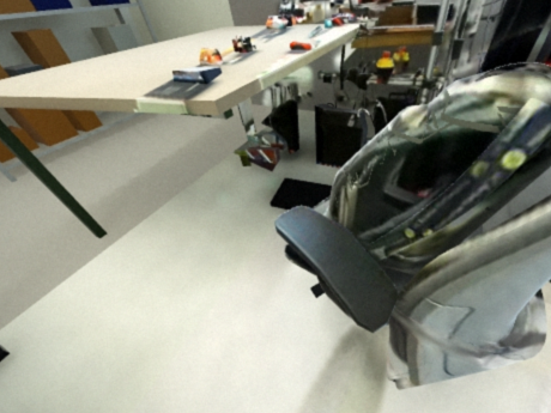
**Question:** What distance is the surface at <35, 368> from the camera at?
A: 153.6 cm B: 104.0 cm
**Answer:** B

**Question:** is the surface at <488, 89> more distant from the lens than the surface at <371, 362>
A: No B: Yes
**Answer:** A

**Question:** distance from camera to the surface at <17, 332>?
A: 11.5 cm B: 24.9 cm C: 54.0 cm D: 117.2 cm
**Answer:** D

**Question:** Taking 200 cm as the threshold, is the surface at <231, 211> beyond it from the camera?
A: No B: Yes
**Answer:** A

**Question:** What's the distance to the surface at <320, 222> from the camera position?
A: 69.4 cm B: 101.0 cm C: 32.8 cm D: 47.7 cm
**Answer:** D

**Question:** what depth is the surface at <450, 166> at
A: 12.0 cm B: 25.8 cm
**Answer:** B

**Question:** Next, the distance between the surface at <371, 362> and the surface at <35, 368>.
A: 119.5 cm B: 82.1 cm
**Answer:** A

**Question:** How far apart are the surface at <17, 332> and the surface at <488, 89> in real space, point to point?
A: 111.3 cm B: 167.4 cm
**Answer:** B

